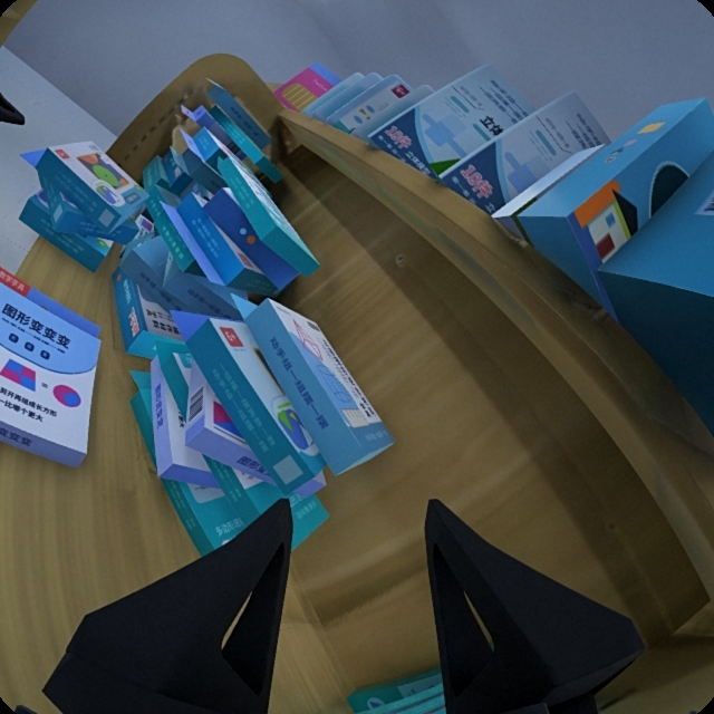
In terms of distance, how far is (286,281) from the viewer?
33.7 centimetres

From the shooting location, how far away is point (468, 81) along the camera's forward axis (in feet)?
0.948

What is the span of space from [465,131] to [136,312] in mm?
389

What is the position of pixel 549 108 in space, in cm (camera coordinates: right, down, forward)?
(18.0, -23.2, 22.2)

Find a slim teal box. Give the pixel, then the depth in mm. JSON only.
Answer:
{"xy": [256, 212], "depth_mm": 282}

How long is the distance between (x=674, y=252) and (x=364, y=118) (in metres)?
0.435

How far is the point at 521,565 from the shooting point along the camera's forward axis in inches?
2.18

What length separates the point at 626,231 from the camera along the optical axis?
14.0cm

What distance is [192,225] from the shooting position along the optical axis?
0.297 m

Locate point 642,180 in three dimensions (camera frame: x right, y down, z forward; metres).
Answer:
(0.165, -0.103, 0.129)

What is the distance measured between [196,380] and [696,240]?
1.002ft

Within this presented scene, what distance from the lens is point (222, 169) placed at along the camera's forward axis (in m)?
0.332

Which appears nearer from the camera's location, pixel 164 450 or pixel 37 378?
pixel 37 378

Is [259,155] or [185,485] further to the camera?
[259,155]

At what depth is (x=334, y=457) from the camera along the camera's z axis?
8.04 inches

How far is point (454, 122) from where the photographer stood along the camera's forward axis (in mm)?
301

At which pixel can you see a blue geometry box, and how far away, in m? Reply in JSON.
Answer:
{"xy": [340, 420], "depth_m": 0.206}

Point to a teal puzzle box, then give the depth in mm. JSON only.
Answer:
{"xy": [247, 373], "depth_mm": 202}

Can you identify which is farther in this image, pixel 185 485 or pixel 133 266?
pixel 133 266

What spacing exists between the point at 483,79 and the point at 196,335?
1.341 feet
